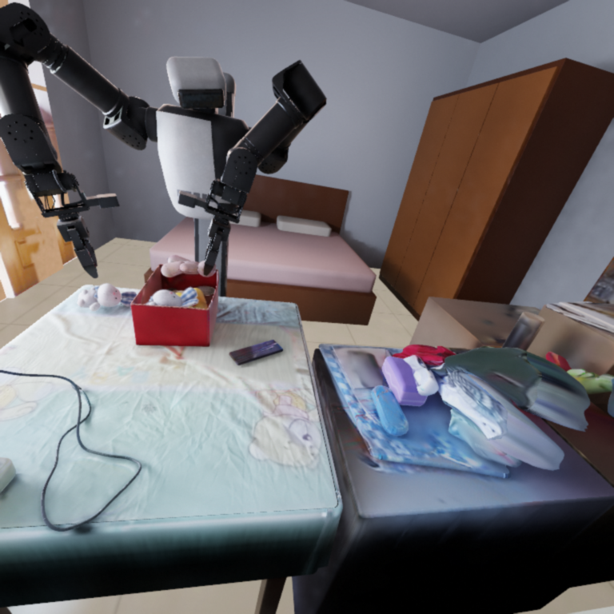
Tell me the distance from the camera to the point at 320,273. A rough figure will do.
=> 239 centimeters
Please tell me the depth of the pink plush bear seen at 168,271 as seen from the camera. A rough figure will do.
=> 87 centimeters
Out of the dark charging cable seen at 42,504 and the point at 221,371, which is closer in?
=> the dark charging cable seen at 42,504
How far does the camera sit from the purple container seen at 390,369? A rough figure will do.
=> 79 centimeters
